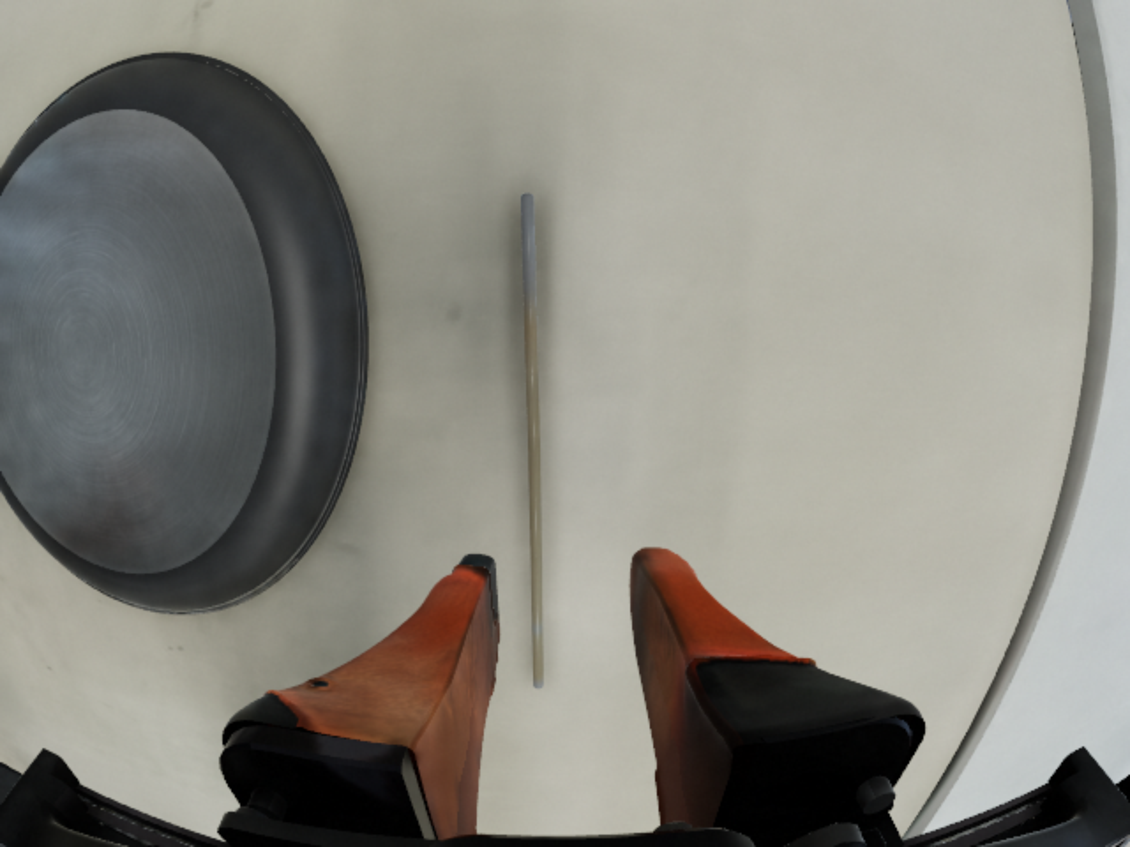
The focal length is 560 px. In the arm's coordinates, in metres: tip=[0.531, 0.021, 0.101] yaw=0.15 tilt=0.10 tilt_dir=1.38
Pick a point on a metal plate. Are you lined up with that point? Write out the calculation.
Metal plate: pixel (138, 487)
Going straight down, the gripper lands at: (554, 462)
Offset right in the image: about -0.173 m
Offset up in the image: about -0.008 m
Image right, in the arm's axes = (cos(yaw), sin(yaw)) = (cos(0.15), sin(0.15)) = (0.989, 0.149)
Image up, in the arm's axes = (-sin(yaw), cos(yaw)) = (-0.149, 0.989)
Move = offset right * image right + offset up * image up = -0.173 * (0.989, 0.149) + (-0.008) * (-0.149, 0.989) = (-0.170, -0.034) m
Goal = tip + move = (0.531, 0.021) + (-0.170, -0.034) = (0.361, -0.013) m
Distance to move = sqrt((-0.170)^2 + (-0.034)^2) = 0.173 m
Lined up (within 0.02 m)? 0.173 >= 0.02, so no
